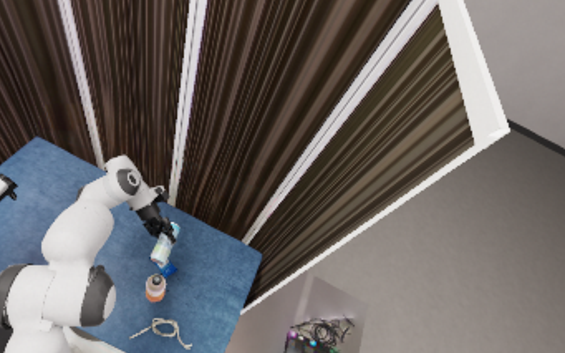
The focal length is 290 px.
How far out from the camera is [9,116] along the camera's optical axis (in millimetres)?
1150

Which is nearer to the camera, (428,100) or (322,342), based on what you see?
(428,100)

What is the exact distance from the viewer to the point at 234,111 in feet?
3.63

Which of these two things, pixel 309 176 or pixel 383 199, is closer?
pixel 383 199

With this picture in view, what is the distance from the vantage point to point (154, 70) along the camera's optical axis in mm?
1048

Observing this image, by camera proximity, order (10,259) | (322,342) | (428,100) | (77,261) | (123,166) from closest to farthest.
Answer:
(77,261)
(428,100)
(123,166)
(10,259)
(322,342)

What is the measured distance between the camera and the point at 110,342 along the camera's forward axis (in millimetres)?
899

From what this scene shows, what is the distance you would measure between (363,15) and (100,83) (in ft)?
3.42

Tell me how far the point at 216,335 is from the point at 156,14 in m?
1.13

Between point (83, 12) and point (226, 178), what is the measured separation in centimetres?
83.2

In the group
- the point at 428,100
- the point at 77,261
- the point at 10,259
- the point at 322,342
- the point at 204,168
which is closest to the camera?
the point at 77,261

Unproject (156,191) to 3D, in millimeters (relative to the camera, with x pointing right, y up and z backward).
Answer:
(-435, -50, -949)

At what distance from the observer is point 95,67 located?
1.14 m

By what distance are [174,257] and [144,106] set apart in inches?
25.64

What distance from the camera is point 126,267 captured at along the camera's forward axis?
1.06 m

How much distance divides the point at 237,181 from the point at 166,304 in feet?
2.13

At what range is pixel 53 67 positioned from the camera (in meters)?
1.11

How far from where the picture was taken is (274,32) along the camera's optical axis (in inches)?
34.74

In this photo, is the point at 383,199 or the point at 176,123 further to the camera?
the point at 176,123

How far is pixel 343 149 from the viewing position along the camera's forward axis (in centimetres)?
97.1

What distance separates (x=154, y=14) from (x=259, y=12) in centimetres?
33.4

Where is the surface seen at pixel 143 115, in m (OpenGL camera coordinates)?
(-0.613, 0.269, -1.233)

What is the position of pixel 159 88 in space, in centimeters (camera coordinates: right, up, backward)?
(-47.1, 33.3, -109.3)
